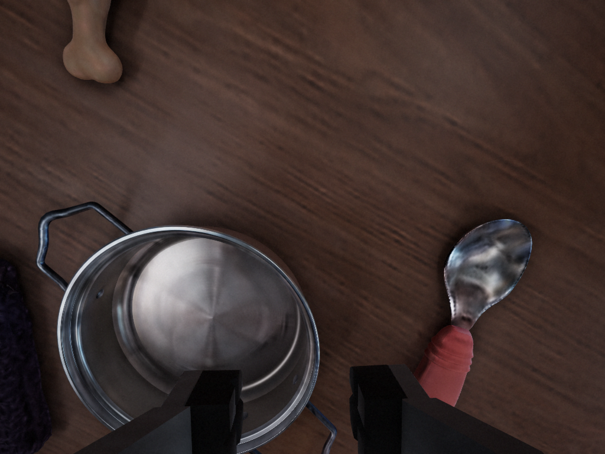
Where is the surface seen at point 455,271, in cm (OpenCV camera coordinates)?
(6.8, 2.0, 13.8)

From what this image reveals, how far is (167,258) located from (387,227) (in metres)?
0.099

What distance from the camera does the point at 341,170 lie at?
133 mm

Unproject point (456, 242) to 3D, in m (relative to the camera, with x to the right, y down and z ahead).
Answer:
(0.065, 0.007, 0.134)

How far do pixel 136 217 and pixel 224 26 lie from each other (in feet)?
0.286

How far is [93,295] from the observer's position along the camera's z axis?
4.90 inches

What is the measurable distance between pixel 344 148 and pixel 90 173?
109mm

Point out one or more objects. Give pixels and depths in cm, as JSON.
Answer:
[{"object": "spoon", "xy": [484, 279], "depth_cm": 13.9}, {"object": "silver pan", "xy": [137, 284], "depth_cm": 14.5}]

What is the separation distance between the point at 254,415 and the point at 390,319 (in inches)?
2.98

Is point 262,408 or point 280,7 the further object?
point 262,408

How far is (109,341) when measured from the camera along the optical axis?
14.1 centimetres

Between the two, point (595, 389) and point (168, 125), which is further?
point (595, 389)

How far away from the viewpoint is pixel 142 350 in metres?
0.153

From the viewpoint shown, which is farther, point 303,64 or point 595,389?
point 595,389

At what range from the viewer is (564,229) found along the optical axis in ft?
0.446

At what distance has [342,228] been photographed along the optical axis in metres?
0.138

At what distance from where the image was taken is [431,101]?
0.126 metres

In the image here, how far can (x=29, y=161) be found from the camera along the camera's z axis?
0.444 feet
